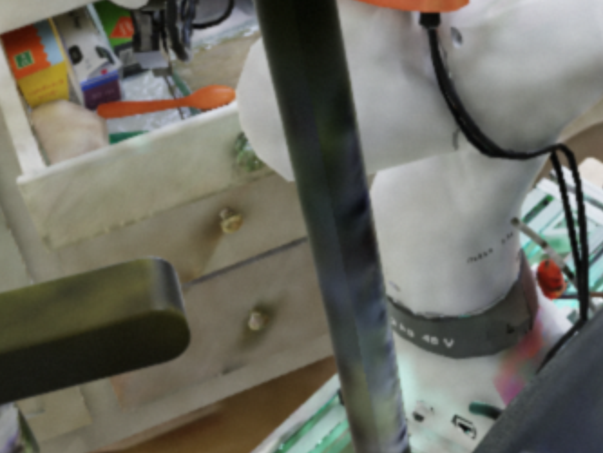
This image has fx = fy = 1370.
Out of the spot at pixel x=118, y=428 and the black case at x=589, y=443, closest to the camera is the black case at x=589, y=443.
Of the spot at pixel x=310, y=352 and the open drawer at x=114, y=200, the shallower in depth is the open drawer at x=114, y=200.
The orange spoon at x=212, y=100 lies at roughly one hundred fifty centimetres from the camera.
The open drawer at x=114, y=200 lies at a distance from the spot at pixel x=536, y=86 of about sixty-four centimetres.
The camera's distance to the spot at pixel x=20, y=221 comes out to one hundred seventy-one centimetres.
